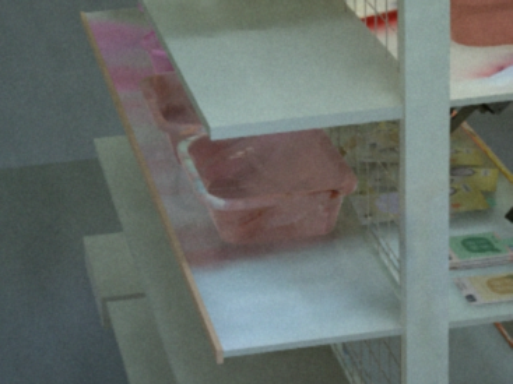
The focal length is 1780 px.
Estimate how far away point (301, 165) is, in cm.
326.7
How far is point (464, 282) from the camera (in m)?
2.845
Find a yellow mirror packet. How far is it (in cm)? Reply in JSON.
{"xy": [473, 157], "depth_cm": 330.6}
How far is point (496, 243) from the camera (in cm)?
293.4
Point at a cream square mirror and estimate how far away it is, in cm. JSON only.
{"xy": [478, 289], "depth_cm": 281.5}
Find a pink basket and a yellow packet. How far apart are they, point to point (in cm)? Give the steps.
Pink basket: pixel (311, 176), depth ≈ 323.4 cm
Yellow packet: pixel (470, 198), depth ≈ 311.3 cm
Offset across the image ≈ 27.2 cm
Depth offset = 323.4 - 311.3 = 12.1 cm
Distance = √(offset across the image² + depth offset²) = √(27.2² + 12.1²) = 29.8 cm
